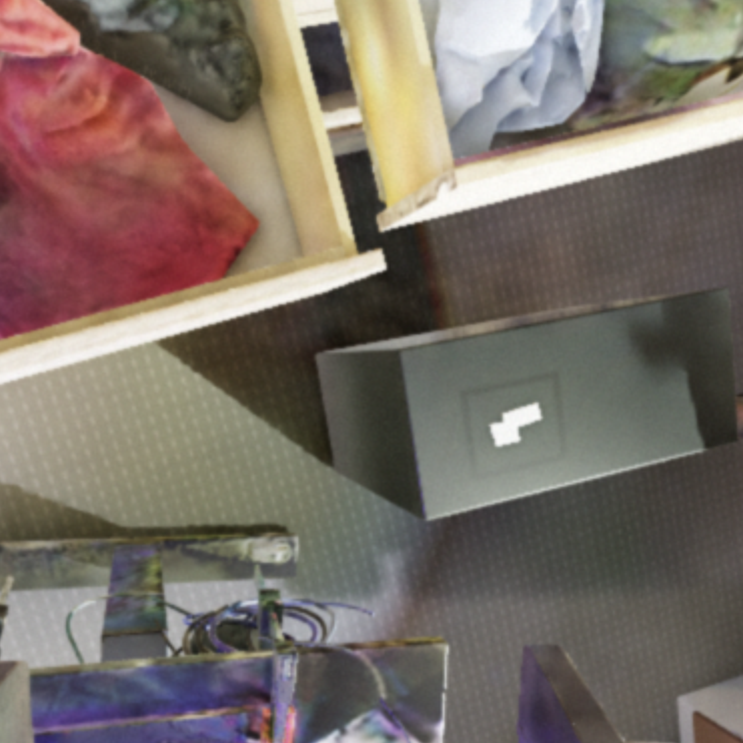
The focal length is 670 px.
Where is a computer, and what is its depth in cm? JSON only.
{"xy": [443, 413], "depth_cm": 91.8}
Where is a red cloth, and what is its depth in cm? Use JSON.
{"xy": [41, 235], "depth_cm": 62.5}
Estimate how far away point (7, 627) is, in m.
1.249
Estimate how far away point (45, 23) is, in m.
0.535
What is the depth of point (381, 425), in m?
1.019
